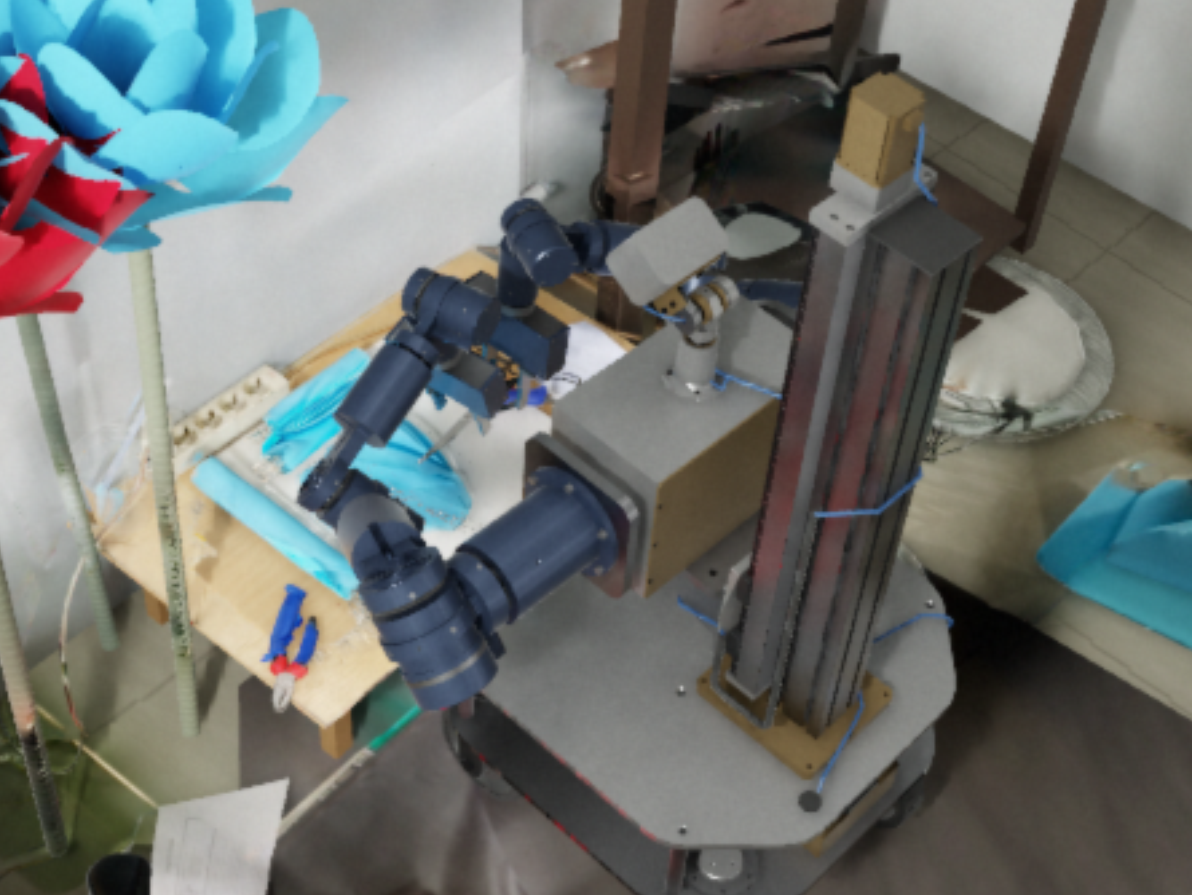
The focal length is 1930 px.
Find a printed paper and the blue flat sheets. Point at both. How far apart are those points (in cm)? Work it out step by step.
Printed paper: pixel (210, 840), depth: about 256.2 cm
Blue flat sheets: pixel (1126, 590), depth: about 310.7 cm
Gap in the image plane: about 132.3 cm
Depth gap = 310.7 - 256.2 = 54.5 cm
Straight-line distance = sqrt(gap in the image plane^2 + depth gap^2) = sqrt(132.3^2 + 54.5^2) = 143.1 cm
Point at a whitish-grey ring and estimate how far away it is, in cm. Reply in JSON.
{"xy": [1075, 309], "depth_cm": 354.3}
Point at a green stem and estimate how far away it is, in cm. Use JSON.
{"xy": [175, 582], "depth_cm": 242.4}
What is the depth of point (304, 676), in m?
2.491
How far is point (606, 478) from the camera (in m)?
2.150
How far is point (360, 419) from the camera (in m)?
2.276
